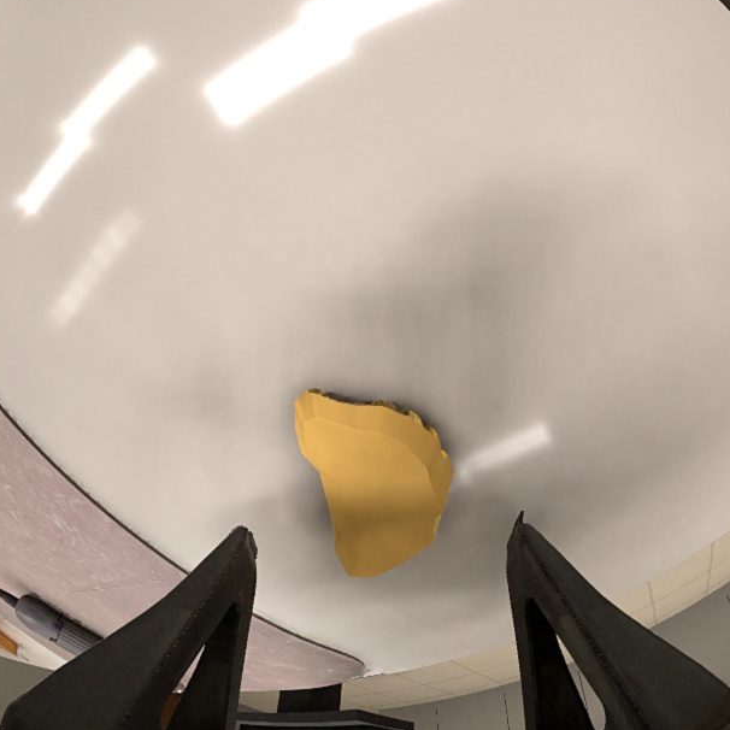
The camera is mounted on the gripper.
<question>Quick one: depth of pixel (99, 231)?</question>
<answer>8.2 cm</answer>
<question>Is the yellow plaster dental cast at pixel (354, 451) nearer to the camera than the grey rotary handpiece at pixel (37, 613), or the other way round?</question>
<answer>the yellow plaster dental cast</answer>
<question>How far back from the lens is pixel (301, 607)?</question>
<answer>16.0 cm</answer>
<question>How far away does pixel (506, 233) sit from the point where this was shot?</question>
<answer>8.0 cm</answer>
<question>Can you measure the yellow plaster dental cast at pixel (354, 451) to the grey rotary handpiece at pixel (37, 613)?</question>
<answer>33.1 cm</answer>
